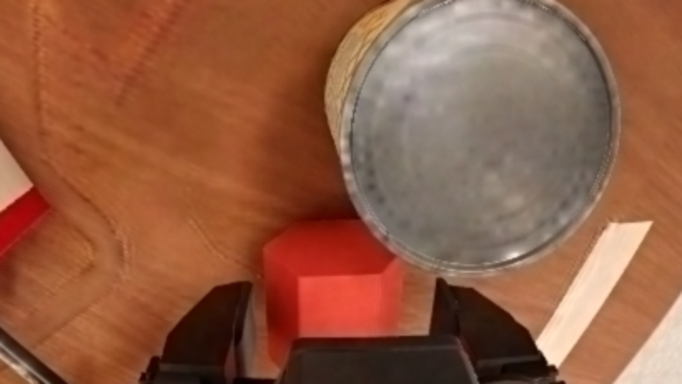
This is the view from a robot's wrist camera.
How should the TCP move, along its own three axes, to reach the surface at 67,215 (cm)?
Travel 9 cm left, 2 cm up and 2 cm forward.
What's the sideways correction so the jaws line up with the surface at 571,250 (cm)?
Looks like 9 cm right.
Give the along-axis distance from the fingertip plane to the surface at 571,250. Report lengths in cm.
About 3 cm.
